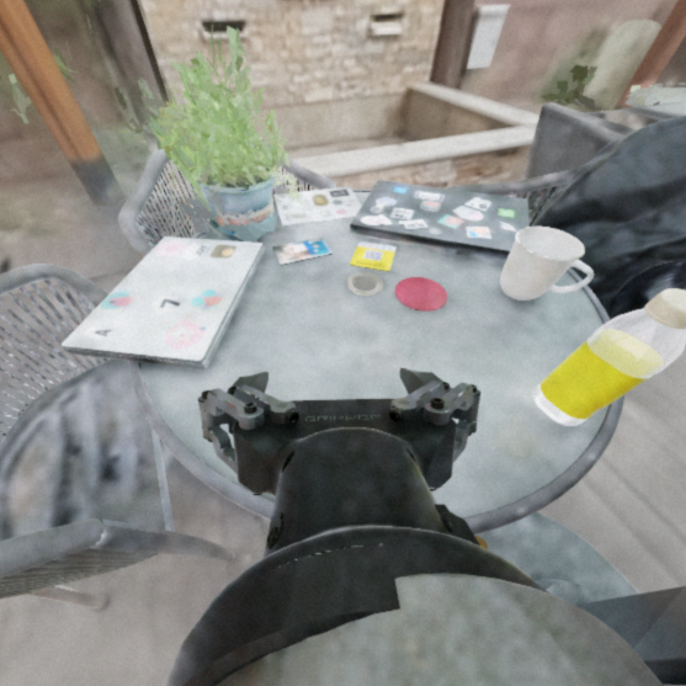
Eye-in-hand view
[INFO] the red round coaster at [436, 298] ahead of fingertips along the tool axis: 29 cm
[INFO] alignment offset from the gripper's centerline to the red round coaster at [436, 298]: right 19 cm, then up 3 cm
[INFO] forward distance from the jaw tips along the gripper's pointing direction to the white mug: 22 cm
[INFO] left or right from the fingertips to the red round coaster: right
